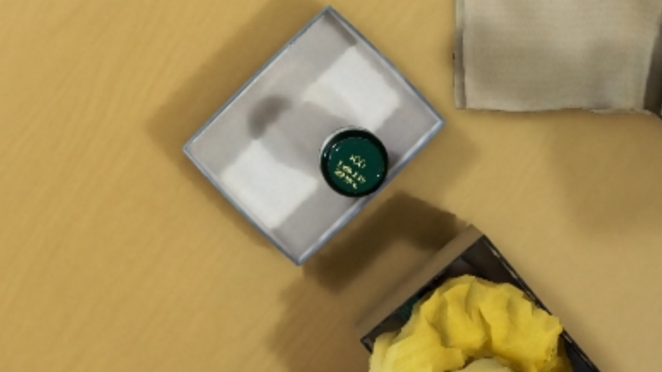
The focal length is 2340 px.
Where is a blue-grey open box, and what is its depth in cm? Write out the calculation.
Pixel: (299, 91)
Endpoints: (239, 210), (389, 61)
Size in pixels = √((389 − 239)² + (210 − 61)²) = 211 px
Physical size ≈ 16.2 cm
Depth = focal length × physical size ÷ size in pixels = 2340 × 16.2 ÷ 211 = 179.7 cm
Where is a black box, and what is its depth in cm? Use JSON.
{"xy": [386, 314], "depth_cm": 170.4}
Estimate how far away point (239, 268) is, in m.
1.809
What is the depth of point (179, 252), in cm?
181.3
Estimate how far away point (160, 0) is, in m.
1.822
